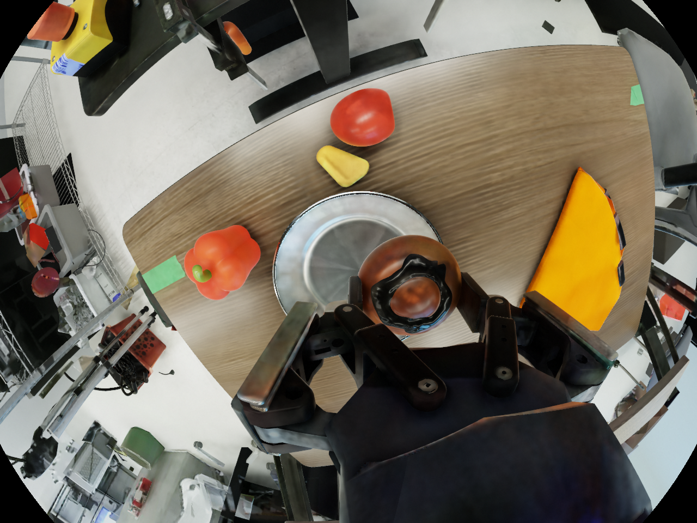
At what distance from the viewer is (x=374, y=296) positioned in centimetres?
15.0

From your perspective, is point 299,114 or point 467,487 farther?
point 299,114

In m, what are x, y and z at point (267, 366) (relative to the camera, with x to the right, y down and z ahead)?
(-0.026, 0.034, 0.079)

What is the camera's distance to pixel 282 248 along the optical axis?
0.647 ft

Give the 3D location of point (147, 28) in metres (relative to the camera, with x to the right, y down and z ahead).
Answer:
(-0.189, -0.220, 0.136)

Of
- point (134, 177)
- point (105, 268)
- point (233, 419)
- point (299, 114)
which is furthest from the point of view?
point (233, 419)

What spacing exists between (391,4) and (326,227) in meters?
0.972

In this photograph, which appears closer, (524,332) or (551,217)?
(524,332)

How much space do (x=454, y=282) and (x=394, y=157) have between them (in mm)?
105

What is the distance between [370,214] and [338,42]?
1.593 ft

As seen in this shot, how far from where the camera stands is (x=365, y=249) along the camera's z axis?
0.720 feet

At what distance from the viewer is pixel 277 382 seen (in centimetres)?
7.7

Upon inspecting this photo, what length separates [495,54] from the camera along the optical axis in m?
0.155

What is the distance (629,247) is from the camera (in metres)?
0.214

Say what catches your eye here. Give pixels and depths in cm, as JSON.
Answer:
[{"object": "red bell pepper", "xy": [232, 253], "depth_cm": 17.2}, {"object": "orange folded cloth", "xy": [584, 238], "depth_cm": 19.7}, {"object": "red tomato", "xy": [352, 120], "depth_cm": 14.9}, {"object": "yellow toy", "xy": [335, 157], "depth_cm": 18.4}, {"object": "clamp", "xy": [179, 20], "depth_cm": 10.8}]

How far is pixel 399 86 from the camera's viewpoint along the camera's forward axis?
17.2cm

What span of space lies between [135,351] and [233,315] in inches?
47.47

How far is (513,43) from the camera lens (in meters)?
0.650
